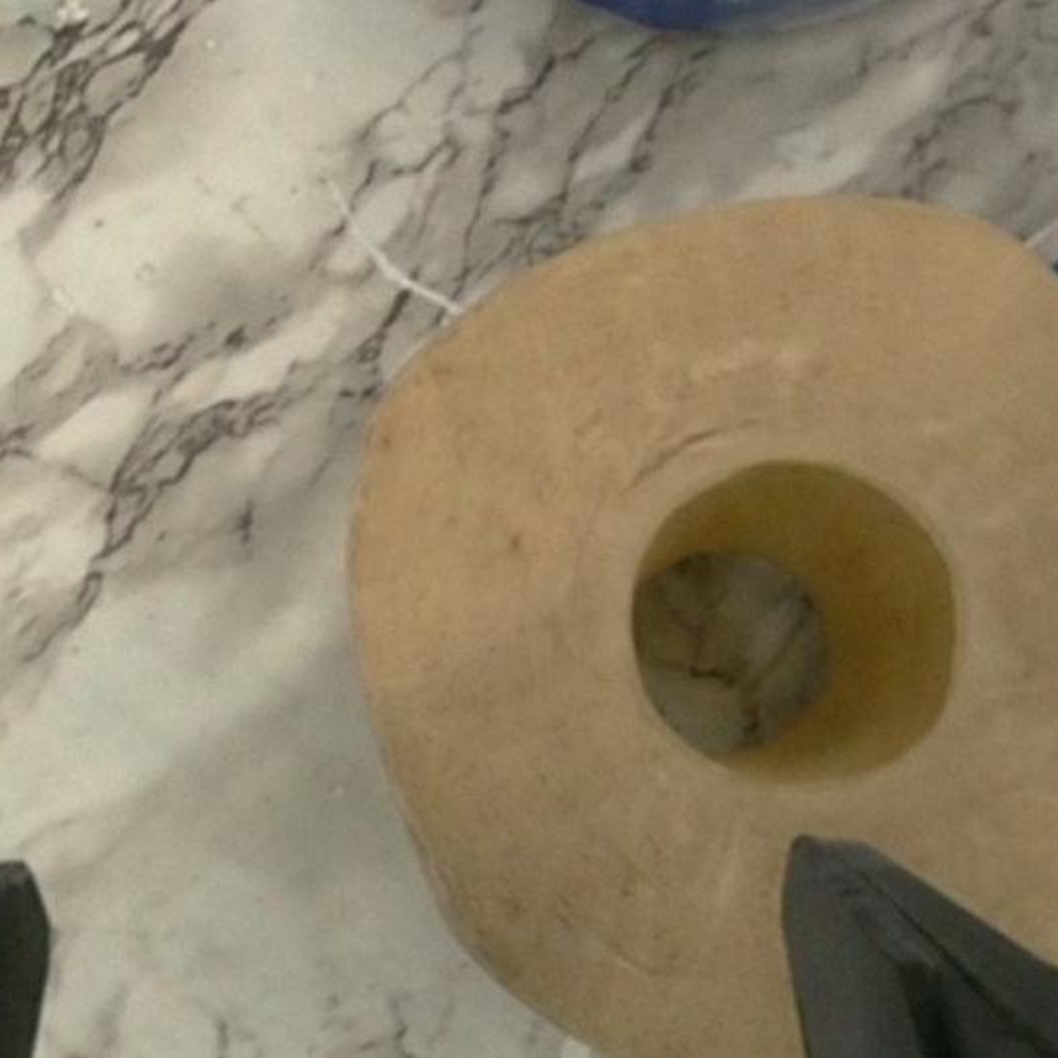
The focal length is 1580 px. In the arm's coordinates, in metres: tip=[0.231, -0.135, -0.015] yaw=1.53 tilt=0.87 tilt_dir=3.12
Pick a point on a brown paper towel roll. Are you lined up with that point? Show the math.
Brown paper towel roll: pixel (1055, 775)
Where the gripper would land if lowered straight down: (458, 790)
Offset right in the picture ≈ 0.072 m
Offset up in the picture ≈ 0.000 m
Picture right, in the arm's axes = (cos(yaw), sin(yaw)) = (cos(1.53), sin(1.53)) = (0.041, 0.999)
Picture up, in the arm's axes = (-sin(yaw), cos(yaw)) = (-0.999, 0.041)
Move = offset right · picture right + offset up · picture up = 0.072 · (0.041, 0.999) + 0.000 · (-0.999, 0.041) = (0.003, 0.072) m
Goal = tip + move = (0.231, -0.135) + (0.003, 0.072) = (0.234, -0.063) m
Length of the move = √(0.003² + 0.072²) = 0.072 m
Lined up (within 0.02 m)? 0.072 ≥ 0.02, so no
